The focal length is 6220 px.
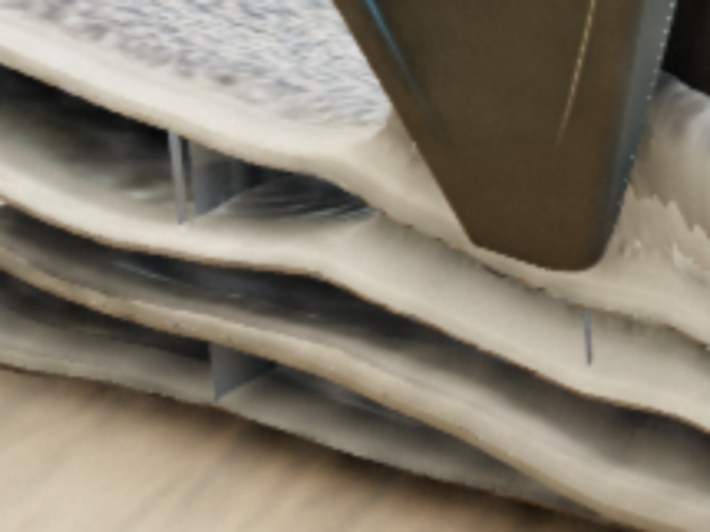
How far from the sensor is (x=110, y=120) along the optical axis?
0.54 meters

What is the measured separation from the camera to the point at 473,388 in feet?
1.66

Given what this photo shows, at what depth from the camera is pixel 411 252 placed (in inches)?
19.77

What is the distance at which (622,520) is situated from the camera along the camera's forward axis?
19.52 inches

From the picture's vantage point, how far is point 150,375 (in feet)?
1.76

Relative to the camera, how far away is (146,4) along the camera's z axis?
542 millimetres

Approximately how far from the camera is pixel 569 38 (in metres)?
0.47

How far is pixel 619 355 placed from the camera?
0.49 meters

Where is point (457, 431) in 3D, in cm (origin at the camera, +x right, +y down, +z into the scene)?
(0.8, 1.3, 50.5)

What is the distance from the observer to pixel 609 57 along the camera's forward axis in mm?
468

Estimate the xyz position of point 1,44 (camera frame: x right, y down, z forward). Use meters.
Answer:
(-0.030, -0.019, 0.528)

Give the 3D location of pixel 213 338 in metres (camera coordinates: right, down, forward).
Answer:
(-0.012, 0.006, 0.524)
